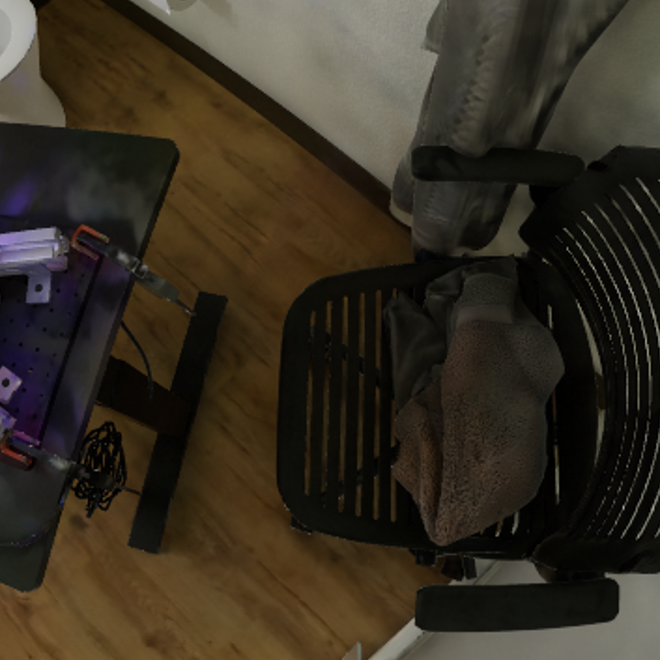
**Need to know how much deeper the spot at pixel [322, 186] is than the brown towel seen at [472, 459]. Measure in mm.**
About 824 mm

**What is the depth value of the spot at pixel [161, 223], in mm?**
About 1544 mm

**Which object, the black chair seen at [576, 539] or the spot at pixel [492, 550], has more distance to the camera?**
The spot at pixel [492, 550]

